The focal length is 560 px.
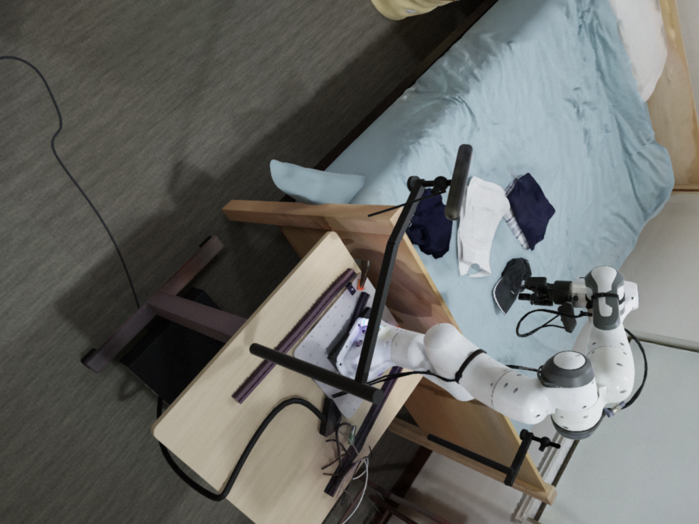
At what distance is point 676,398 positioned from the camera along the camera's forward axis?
2.863 meters

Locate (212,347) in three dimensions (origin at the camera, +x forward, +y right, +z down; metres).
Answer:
(2.173, -0.529, 0.331)

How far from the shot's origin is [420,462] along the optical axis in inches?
127.68

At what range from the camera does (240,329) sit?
1541 mm

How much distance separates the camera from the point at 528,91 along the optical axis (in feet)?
7.492

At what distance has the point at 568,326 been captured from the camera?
1.698 metres

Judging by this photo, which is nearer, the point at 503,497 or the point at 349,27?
the point at 349,27

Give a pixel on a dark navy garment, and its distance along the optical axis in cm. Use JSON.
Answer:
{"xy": [531, 202], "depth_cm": 231.4}

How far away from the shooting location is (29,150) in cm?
185.2

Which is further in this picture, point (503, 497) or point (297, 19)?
point (503, 497)

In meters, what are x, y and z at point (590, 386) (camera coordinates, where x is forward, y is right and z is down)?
(1.255, 0.537, 0.278)

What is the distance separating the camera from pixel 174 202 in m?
2.192

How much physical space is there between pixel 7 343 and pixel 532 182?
6.640 ft

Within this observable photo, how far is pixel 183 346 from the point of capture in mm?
2094

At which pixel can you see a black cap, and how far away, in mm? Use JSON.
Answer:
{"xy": [502, 290], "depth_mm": 2280}

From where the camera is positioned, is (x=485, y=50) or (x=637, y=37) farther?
(x=637, y=37)

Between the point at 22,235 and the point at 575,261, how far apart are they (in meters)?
2.330

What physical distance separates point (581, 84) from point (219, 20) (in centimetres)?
162.0

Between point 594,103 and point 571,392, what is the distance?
1880 millimetres
